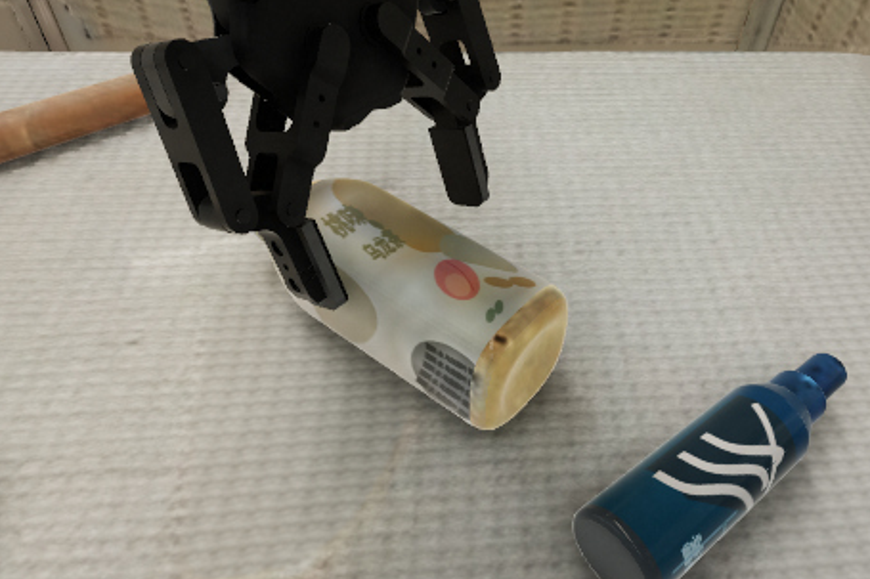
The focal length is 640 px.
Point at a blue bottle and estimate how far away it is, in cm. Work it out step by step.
Pixel: (750, 448)
Endpoints: (682, 429), (753, 506)
Span in pixels = √((753 − 682)² + (506 − 429)²) = 105 px
True span ≈ 3.9 cm
Distance from the camera = focal length × true span ÷ span in pixels = 640 × 3.9 ÷ 105 = 23.8 cm
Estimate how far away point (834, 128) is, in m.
0.475
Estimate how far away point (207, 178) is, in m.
0.205
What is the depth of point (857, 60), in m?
0.542
